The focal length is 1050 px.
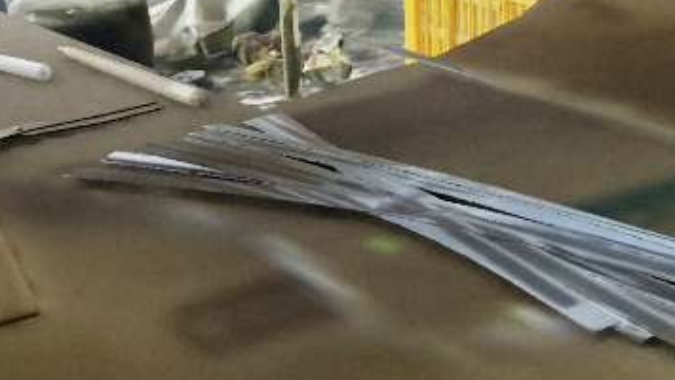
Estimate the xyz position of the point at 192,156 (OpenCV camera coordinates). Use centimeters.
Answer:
(-8.1, -1.9, 58.8)

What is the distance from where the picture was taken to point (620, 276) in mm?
436

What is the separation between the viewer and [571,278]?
435 mm

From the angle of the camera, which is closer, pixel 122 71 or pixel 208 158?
pixel 208 158

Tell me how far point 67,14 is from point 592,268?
1.520 meters

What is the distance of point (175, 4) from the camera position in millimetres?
2106

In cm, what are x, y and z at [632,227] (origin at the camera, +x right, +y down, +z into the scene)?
(13.4, 1.7, 47.6)

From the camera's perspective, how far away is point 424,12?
4.009 feet

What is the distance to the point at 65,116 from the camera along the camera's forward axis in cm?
66.4

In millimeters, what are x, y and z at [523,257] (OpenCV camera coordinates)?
(81, 29, 454)

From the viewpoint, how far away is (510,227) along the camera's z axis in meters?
0.478

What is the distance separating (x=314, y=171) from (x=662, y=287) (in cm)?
20.3

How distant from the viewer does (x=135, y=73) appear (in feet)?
2.396

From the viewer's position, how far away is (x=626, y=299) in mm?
417

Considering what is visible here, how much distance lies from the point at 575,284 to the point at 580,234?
43 millimetres

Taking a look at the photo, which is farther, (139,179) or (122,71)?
(122,71)

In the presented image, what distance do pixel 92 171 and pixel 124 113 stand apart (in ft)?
0.361

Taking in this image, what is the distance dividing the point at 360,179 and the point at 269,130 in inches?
3.97

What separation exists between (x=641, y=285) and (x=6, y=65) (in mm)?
524

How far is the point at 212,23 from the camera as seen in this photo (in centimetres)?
206.3
